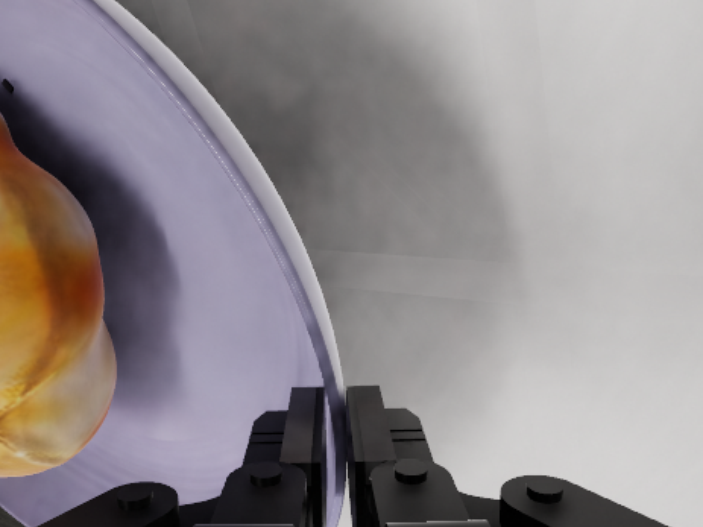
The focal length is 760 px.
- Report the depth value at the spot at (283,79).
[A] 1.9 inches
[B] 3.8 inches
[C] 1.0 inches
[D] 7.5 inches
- [D] 7.5 inches
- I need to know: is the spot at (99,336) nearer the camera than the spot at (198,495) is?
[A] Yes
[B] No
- [A] Yes
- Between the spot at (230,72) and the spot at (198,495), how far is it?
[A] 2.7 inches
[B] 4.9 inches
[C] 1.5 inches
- [B] 4.9 inches
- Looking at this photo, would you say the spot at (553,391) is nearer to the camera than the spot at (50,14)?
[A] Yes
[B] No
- [B] No
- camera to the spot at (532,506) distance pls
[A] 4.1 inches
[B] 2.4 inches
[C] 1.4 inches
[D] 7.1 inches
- [A] 4.1 inches
